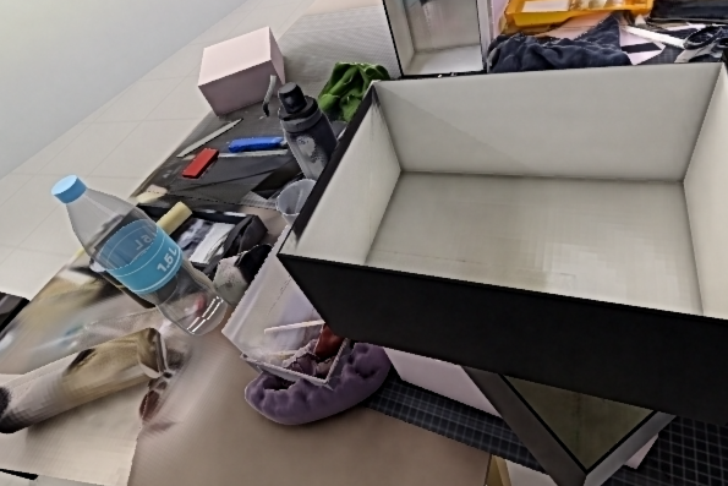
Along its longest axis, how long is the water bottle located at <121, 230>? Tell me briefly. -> Maybe 0.307 meters.
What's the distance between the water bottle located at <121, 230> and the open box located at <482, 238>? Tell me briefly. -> Around 0.430 meters, point to point.
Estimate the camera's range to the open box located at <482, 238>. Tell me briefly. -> Roughly 0.380 meters.
